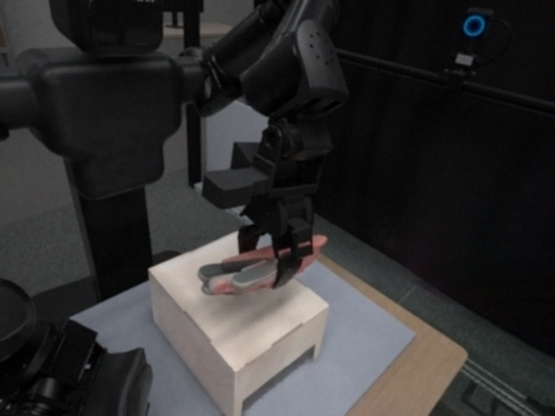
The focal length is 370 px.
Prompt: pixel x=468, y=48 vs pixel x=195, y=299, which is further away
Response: Pixel x=468, y=48 is further.

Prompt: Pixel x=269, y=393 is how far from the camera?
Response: Close to 0.66 m.

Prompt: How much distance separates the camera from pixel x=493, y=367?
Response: Estimated at 1.50 m.

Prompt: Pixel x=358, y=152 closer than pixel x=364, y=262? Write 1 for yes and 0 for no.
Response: 1

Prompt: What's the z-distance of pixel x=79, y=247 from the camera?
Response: Depth: 1.85 m.

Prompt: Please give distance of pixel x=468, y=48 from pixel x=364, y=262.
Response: Roughly 1.18 m.

